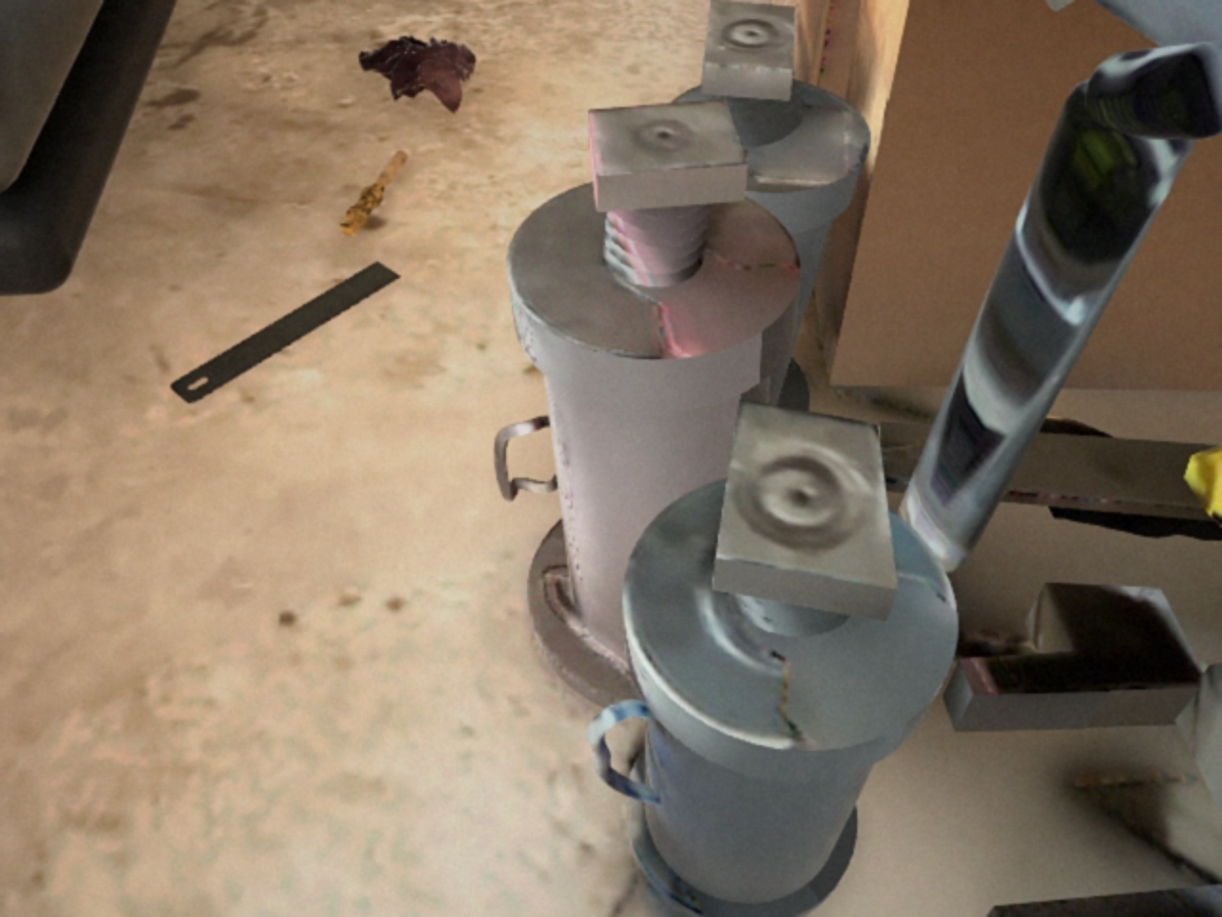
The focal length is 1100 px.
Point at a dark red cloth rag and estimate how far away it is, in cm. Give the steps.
Position in the image: (396, 63)
Edges: (358, 56), (465, 80)
Size in pixels = sqrt((465 - 358)**2 + (80 - 56)**2) = 110 px
Physical size ~ 10.2 cm
Distance = focal length * physical size / size in pixels = 1100 * 10.2 / 110 = 102.0 cm
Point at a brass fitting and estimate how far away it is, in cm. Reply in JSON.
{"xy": [359, 218], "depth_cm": 87.7}
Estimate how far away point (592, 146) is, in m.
0.43
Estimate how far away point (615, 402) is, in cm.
45.5
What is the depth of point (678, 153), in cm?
42.2
